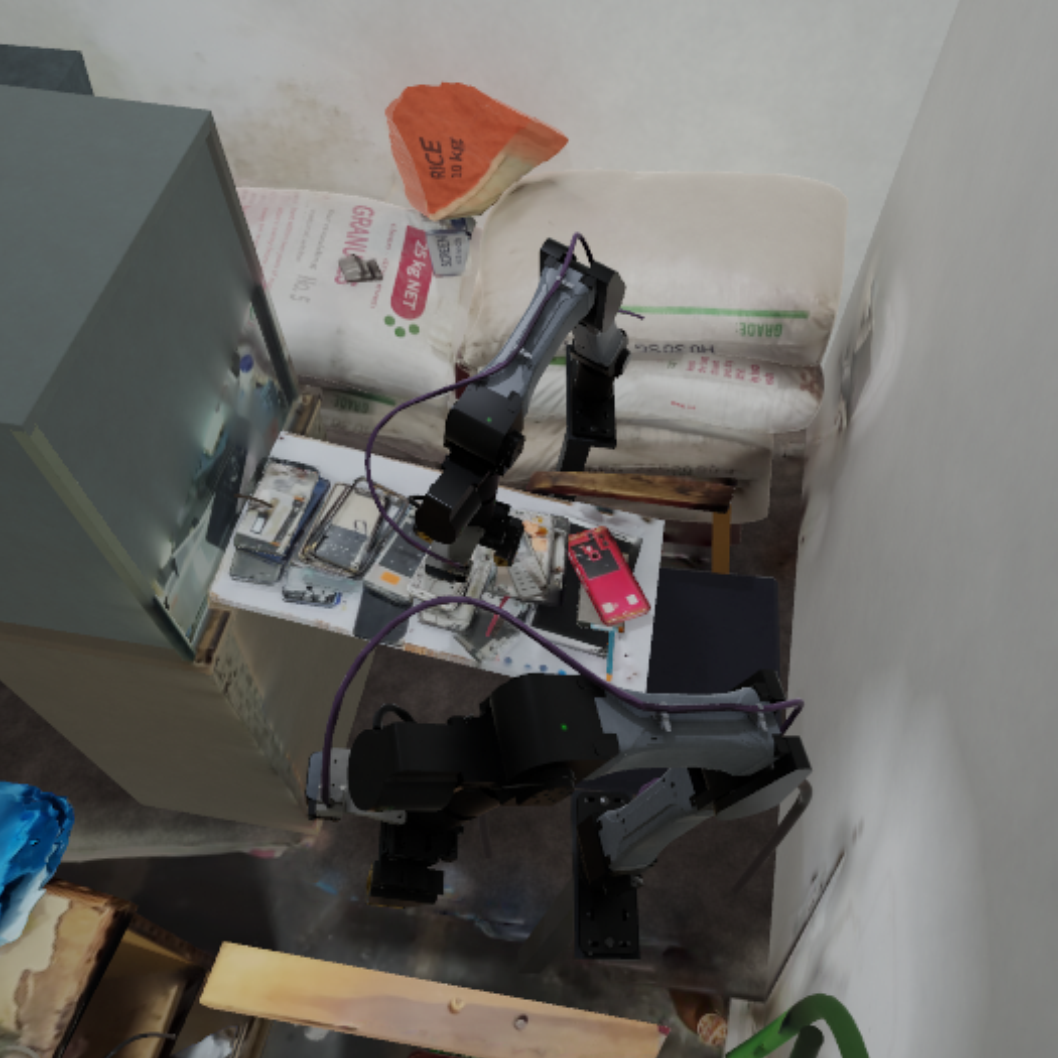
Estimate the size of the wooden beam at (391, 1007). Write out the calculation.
Physical size ≈ 51.9 cm
Opposite edges: (209, 973), (656, 1057)
Size in the image = sqrt((656 - 209)^2 + (1057 - 973)^2) = 455 px
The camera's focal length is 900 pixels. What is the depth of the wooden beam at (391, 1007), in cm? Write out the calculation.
Depth = focal length * physical size / size in the image = 900 * 51.9 / 455 = 102.7 cm
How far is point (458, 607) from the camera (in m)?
1.249
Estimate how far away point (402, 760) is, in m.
0.599
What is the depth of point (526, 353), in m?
1.011
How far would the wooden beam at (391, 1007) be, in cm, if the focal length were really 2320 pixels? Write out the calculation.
Depth = focal length * physical size / size in the image = 2320 * 51.9 / 455 = 264.6 cm
